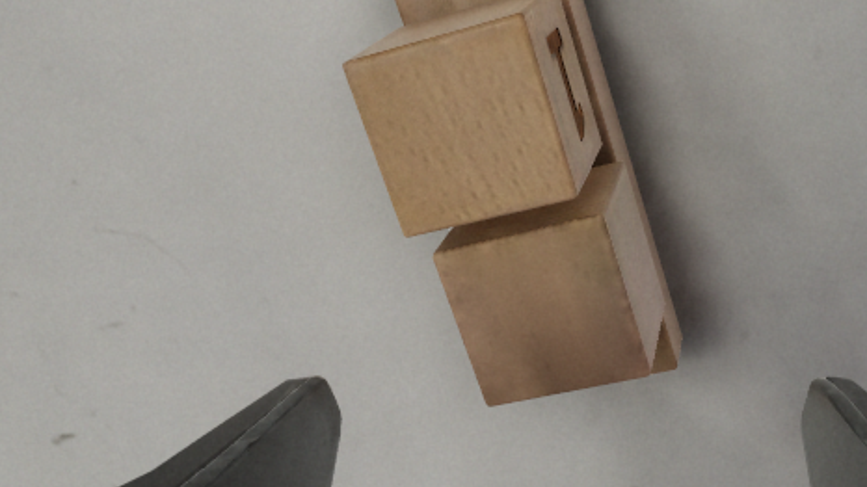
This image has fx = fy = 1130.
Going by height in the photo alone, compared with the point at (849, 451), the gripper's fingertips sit higher.
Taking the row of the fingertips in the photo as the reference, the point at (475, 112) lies above it.
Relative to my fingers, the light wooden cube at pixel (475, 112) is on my left.
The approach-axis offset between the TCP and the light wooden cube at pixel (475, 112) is 5 centimetres.
